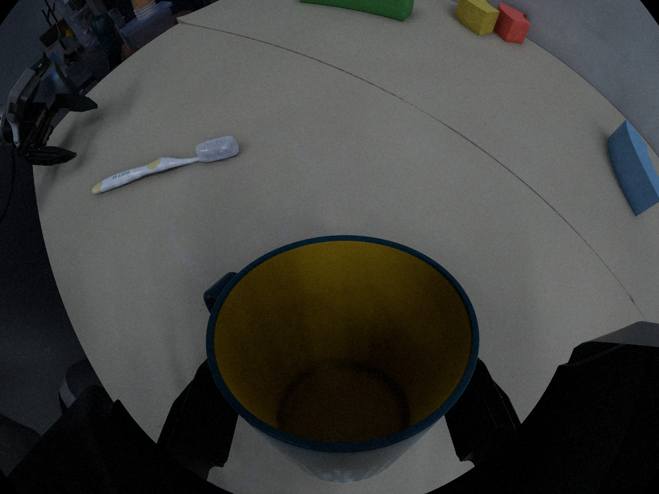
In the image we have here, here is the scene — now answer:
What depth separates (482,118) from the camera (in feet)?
0.78

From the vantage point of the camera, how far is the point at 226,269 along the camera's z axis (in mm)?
193

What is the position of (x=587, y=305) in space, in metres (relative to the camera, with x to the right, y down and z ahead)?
(0.237, 0.054, 0.168)

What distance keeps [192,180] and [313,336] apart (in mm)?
178

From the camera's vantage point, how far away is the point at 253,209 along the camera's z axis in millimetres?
208

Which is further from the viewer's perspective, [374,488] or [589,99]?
[589,99]

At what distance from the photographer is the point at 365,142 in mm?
227

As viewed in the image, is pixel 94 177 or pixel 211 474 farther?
pixel 94 177

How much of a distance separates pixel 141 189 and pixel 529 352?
373 millimetres

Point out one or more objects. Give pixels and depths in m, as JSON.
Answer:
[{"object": "yellow curved block", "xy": [483, 15], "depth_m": 0.269}, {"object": "red block", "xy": [505, 26], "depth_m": 0.287}, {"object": "dark blue mug", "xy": [346, 409], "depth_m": 0.131}, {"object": "white toothbrush", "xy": [219, 150], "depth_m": 0.212}, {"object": "blue curved block", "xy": [621, 157], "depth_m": 0.199}]

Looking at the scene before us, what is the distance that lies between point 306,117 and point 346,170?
0.241ft

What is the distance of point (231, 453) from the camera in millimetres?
148

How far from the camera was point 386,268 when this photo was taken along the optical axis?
11.1 cm

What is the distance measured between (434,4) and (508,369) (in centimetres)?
58.8

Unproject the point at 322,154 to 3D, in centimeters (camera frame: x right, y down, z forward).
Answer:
(-0.6, -7.9, 22.4)

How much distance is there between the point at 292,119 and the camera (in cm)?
23.9

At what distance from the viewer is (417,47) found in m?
0.28

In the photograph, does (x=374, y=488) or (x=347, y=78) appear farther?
(x=347, y=78)
